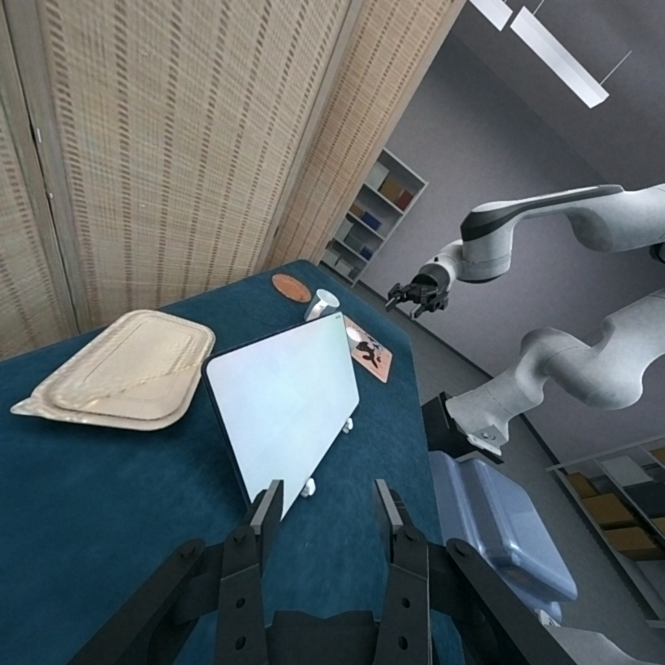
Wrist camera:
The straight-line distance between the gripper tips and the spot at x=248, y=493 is 0.133 m.
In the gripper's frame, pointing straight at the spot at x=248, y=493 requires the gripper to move down.
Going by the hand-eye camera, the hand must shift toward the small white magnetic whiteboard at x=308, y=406 up.
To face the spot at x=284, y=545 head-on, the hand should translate 0.058 m to the left and 0.148 m down.
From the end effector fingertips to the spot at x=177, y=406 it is 0.226 m.
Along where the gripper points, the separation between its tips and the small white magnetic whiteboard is 0.174 m.
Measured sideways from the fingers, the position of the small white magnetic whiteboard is 0.035 m to the left.
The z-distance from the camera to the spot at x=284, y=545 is 0.245 m.
